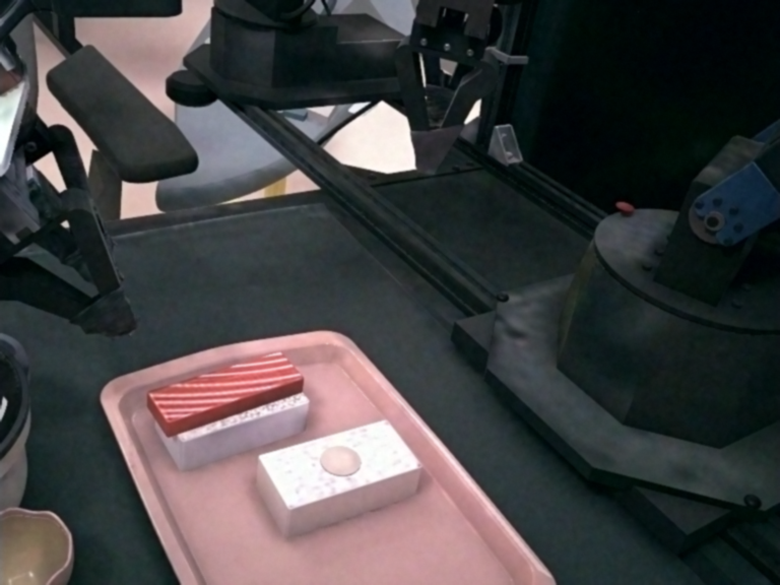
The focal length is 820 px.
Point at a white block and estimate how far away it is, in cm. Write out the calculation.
Position in the image: (346, 491)
Edges: (264, 500), (411, 451)
Span in the image = sqrt((411 - 264)**2 + (500 - 451)**2) = 155 px
True span ~ 7.5 cm
Distance from the camera = focal length * true span / span in the image = 820 * 7.5 / 155 = 39.7 cm
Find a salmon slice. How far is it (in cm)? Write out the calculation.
Position in the image: (195, 392)
Edges: (153, 416), (295, 368)
Span in the image = sqrt((295 - 153)**2 + (416 - 368)**2) = 150 px
True span ~ 7.6 cm
Distance from the camera = focal length * true span / span in the image = 820 * 7.6 / 150 = 41.5 cm
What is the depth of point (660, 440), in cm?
43.5
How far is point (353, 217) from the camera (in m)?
0.657
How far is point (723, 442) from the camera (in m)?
0.434
